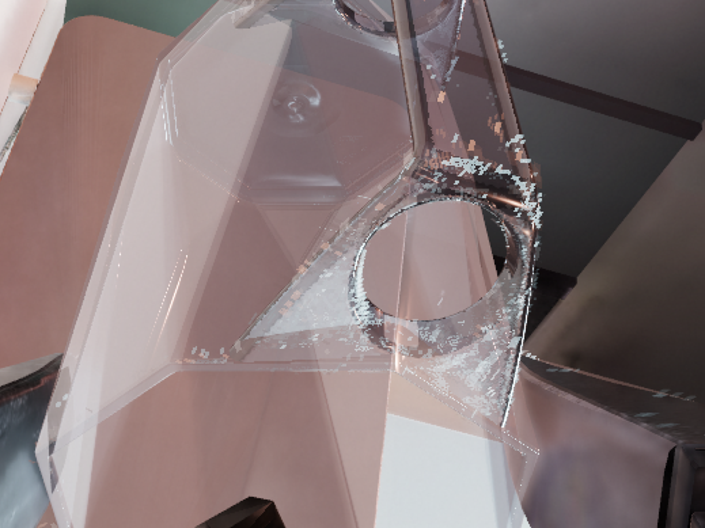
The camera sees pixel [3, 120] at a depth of 94 centimeters.
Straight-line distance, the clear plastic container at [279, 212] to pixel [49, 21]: 94 centimeters.
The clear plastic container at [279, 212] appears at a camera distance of 18 centimeters.
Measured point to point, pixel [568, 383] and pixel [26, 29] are 84 centimeters apart.
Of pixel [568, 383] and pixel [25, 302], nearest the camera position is pixel [568, 383].
